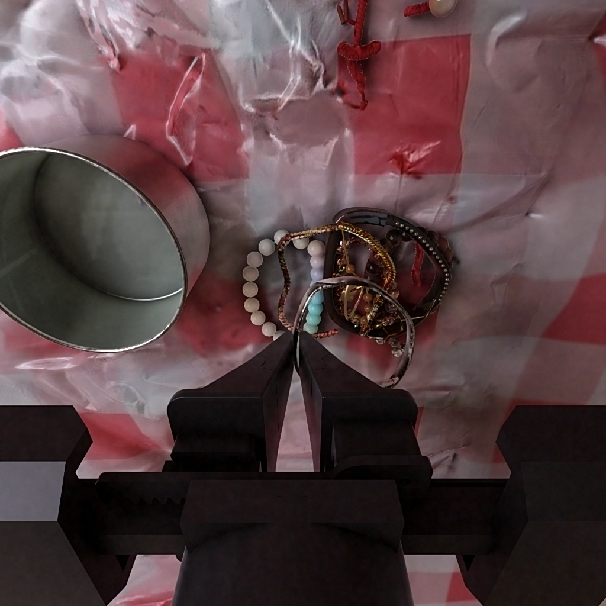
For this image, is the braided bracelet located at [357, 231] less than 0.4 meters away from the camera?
yes

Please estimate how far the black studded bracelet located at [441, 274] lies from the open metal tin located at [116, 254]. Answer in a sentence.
I get 0.185 meters.

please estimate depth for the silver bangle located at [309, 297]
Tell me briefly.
Approximately 0.168 meters.

